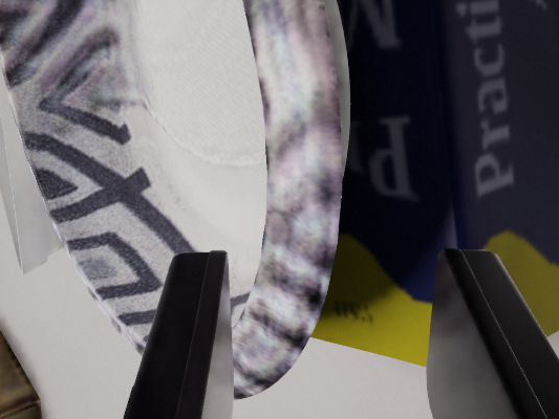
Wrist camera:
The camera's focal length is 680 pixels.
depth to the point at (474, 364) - 63 mm
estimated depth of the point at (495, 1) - 134 mm
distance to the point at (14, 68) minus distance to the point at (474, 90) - 72 mm
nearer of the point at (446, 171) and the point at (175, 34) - the point at (446, 171)
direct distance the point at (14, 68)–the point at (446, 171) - 138 mm
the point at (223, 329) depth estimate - 71 mm
